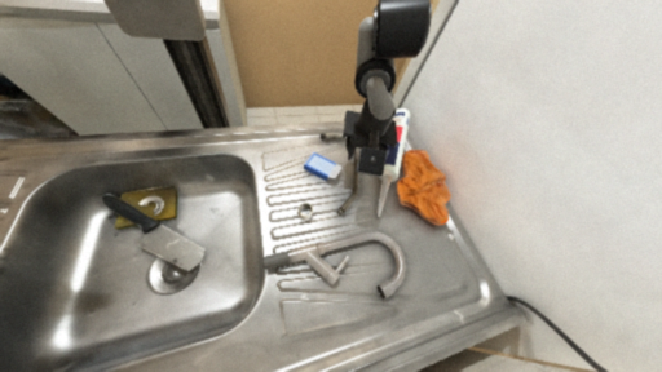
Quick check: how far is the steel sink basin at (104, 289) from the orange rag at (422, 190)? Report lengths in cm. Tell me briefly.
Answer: Roughly 65.4 centimetres.
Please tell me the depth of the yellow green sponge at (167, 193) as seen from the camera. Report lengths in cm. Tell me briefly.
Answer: About 47.9 centimetres.
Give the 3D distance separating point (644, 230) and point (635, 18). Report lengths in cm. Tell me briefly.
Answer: Best guess: 23.3 centimetres.
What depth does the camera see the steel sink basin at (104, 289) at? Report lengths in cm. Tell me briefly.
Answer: The steel sink basin at (104, 289) sits about 38.3 centimetres away.
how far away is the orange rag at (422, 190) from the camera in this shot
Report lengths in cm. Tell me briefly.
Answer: Close to 45.6 centimetres.
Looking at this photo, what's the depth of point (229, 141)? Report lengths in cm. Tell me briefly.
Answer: Roughly 47.9 centimetres from the viewpoint.
